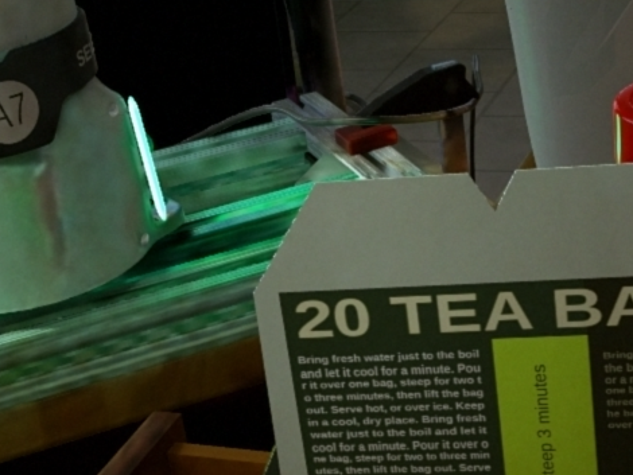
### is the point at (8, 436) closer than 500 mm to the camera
No

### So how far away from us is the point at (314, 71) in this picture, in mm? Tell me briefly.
That's 1150 mm.

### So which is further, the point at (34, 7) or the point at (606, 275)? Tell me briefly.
I think the point at (34, 7).

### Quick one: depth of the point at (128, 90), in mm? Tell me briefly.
Around 1158 mm.

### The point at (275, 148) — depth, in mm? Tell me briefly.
It's roughly 1066 mm from the lens.

